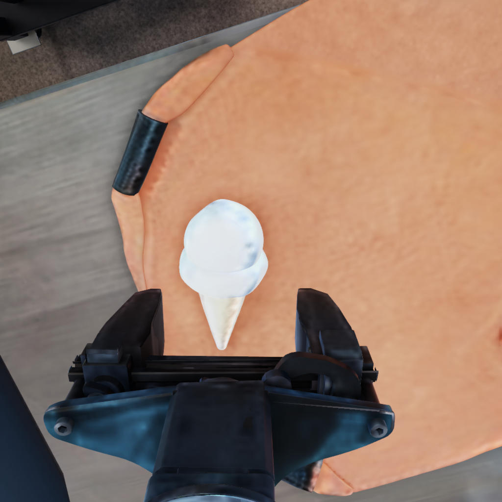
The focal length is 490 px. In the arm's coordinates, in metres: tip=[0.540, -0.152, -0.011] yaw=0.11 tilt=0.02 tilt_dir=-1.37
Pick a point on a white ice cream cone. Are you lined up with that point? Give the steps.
White ice cream cone: at (226, 249)
Where the gripper would land: (231, 284)
Offset right in the image ≈ -0.002 m
Offset up in the image ≈ 0.018 m
Image right, in the arm's axes = (cos(yaw), sin(yaw)) = (cos(0.11), sin(0.11)) = (0.994, 0.110)
Image up, in the arm's axes = (-sin(yaw), cos(yaw)) = (-0.110, 0.994)
Move = offset right * image right + offset up * image up = -0.002 * (0.994, 0.110) + 0.018 * (-0.110, 0.994) = (-0.004, 0.018) m
Target = tip + move = (0.540, -0.152) + (-0.004, 0.018) = (0.536, -0.134) m
Length of the move = sqrt((-0.004)^2 + 0.018^2) = 0.018 m
Lined up (within 0.02 m)? 0.018 < 0.02, so yes
